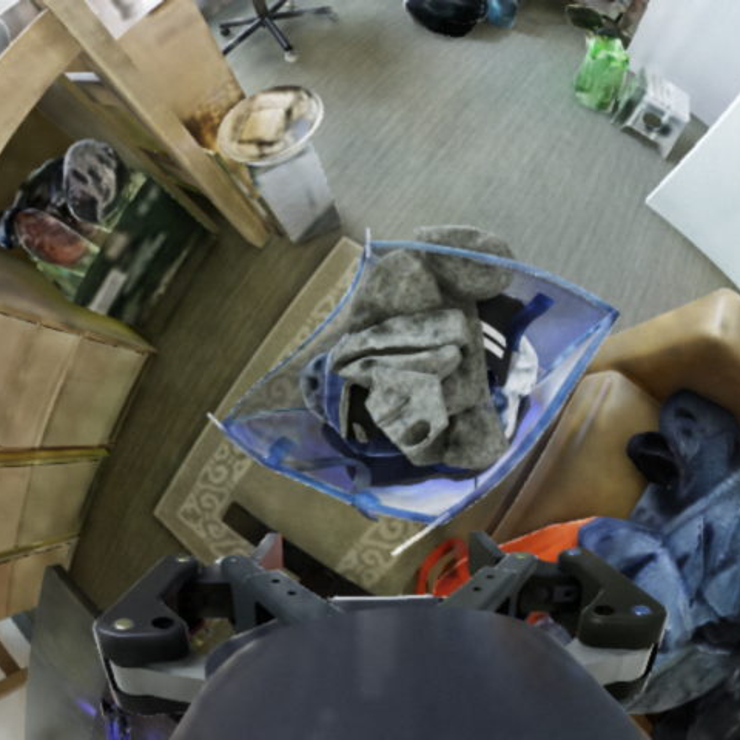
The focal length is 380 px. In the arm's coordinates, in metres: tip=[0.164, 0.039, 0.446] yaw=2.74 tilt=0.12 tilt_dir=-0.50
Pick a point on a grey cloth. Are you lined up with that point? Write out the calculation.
Grey cloth: pixel (387, 359)
Where the gripper would land: (399, 458)
Offset right in the picture ≈ -0.008 m
Offset up in the picture ≈ 0.130 m
Picture right, in the arm's axes = (cos(yaw), sin(yaw)) = (cos(2.74), sin(2.74)) = (-0.920, 0.391)
Picture up, in the arm's axes = (-sin(yaw), cos(yaw)) = (-0.391, -0.920)
Move = offset right · picture right + offset up · picture up = -0.008 · (-0.920, 0.391) + 0.130 · (-0.391, -0.920) = (-0.043, -0.123) m
New position = tip + move = (0.164, 0.039) + (-0.043, -0.123) = (0.121, -0.084) m
Length of the move = √((-0.043)² + (-0.123)²) = 0.130 m
Lined up (within 0.02 m)? 0.130 ≥ 0.02, so no
